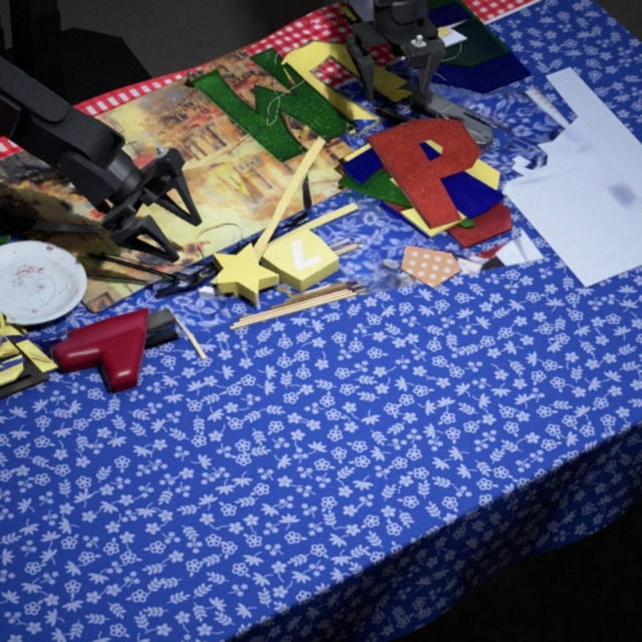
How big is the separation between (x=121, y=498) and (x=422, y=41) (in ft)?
2.369

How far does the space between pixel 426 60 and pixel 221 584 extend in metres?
0.763

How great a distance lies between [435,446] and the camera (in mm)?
3192

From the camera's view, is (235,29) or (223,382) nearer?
(223,382)

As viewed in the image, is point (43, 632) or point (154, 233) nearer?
point (43, 632)

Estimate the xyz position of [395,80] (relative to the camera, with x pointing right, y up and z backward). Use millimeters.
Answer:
(105, 338, -3643)

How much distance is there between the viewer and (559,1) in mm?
3786

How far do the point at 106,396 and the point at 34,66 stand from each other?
3.064ft

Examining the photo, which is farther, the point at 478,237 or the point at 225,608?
the point at 478,237

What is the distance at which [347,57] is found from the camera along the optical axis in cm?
368.3

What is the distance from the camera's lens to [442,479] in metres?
3.156

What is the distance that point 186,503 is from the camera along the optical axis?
10.239 ft

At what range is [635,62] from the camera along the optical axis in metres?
3.697

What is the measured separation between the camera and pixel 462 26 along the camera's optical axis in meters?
3.731

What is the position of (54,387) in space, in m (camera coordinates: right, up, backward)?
(-0.333, -0.083, -3.243)

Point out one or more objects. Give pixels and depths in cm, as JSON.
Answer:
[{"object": "white paper sheet", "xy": [598, 156], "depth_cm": 355.6}, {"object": "red foam letter", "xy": [414, 178], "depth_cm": 348.3}, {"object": "orange card", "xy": [419, 267], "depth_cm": 340.1}, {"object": "white saucer", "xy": [58, 286], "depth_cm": 335.3}, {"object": "navy sheet", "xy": [506, 63], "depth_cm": 368.2}]

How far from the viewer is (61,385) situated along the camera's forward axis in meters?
3.245

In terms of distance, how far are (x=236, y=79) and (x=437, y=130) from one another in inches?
12.09
